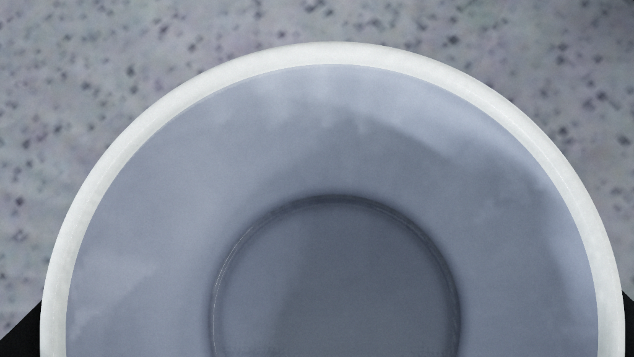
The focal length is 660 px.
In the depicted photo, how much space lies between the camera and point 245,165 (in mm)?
144

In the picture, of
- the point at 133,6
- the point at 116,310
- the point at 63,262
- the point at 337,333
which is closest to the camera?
the point at 63,262

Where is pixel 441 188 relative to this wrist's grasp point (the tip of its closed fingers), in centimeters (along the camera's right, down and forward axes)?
(2.6, -2.1, 2.2)

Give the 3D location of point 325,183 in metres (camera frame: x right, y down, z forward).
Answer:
(0.002, 0.001, 0.179)

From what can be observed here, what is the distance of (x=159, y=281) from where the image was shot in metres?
0.141

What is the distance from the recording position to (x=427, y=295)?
183mm

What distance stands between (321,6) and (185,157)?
0.341 ft

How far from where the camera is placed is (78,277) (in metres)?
0.100

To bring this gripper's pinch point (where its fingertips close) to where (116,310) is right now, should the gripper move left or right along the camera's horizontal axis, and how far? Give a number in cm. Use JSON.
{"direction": "left", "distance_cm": 3.8}

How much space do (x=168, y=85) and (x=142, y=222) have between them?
0.095 m

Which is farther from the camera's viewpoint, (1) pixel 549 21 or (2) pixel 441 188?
(1) pixel 549 21

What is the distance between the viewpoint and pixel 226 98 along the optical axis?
0.354 feet

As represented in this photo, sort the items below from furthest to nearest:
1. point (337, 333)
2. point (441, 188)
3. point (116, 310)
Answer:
point (337, 333) → point (441, 188) → point (116, 310)

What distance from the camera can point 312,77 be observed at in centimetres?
10.9

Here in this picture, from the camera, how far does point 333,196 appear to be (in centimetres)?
18.8

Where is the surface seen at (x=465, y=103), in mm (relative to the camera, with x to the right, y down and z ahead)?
(23, -12, 103)

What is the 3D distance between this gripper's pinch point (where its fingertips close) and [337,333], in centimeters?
5.9

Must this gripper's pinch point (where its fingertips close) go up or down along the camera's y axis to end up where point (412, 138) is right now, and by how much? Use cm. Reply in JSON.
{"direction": "up", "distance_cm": 3.1}

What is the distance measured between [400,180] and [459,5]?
7.2 centimetres

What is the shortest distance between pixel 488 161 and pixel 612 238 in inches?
3.64

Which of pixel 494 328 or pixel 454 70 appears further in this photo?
pixel 494 328

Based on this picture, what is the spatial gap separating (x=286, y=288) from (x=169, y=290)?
0.044m

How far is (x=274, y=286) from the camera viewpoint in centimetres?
18.5

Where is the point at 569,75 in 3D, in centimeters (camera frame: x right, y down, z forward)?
(7.5, -3.0, 19.7)

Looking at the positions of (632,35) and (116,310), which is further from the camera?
(632,35)

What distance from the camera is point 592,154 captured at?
192 mm

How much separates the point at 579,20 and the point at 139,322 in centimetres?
15.3
